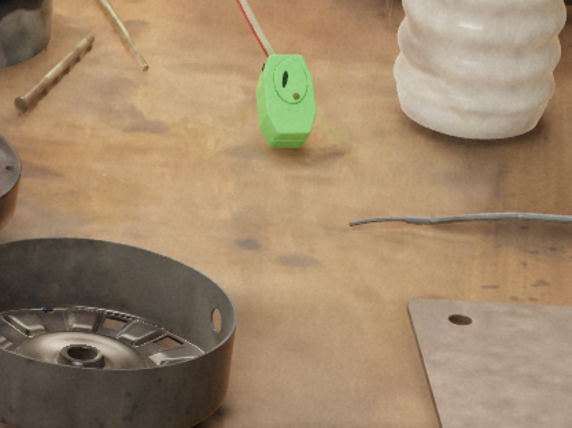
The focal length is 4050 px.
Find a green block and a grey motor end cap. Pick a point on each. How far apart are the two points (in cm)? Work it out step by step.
Green block: at (280, 120), depth ≈ 216.3 cm
Grey motor end cap: at (81, 366), depth ≈ 188.8 cm
Gap in the image plane ≈ 16.6 cm
Depth gap = 216.3 − 188.8 = 27.5 cm
Total distance = √(gap in the image plane² + depth gap²) = √(16.6² + 27.5²) = 32.1 cm
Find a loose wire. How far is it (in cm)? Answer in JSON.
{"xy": [498, 218], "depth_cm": 210.6}
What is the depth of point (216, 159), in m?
2.161
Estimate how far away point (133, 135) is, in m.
2.181
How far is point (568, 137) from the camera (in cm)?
222.5
